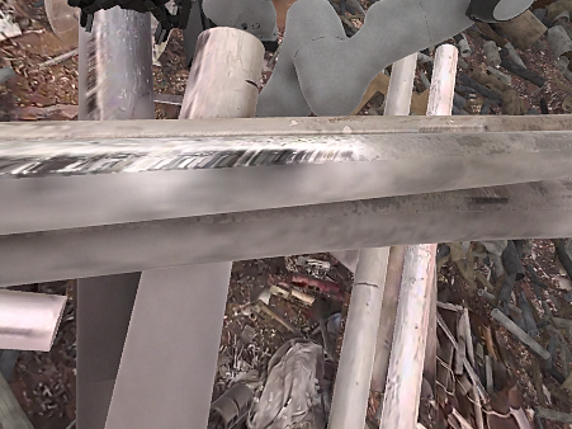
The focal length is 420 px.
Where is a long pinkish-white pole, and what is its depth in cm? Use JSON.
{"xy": [412, 295], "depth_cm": 98.0}
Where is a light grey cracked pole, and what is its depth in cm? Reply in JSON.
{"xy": [373, 268], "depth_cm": 98.3}
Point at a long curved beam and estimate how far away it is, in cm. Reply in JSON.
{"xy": [93, 170], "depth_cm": 33.2}
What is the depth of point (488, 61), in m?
2.101
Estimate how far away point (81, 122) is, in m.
0.490
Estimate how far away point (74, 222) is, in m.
0.339
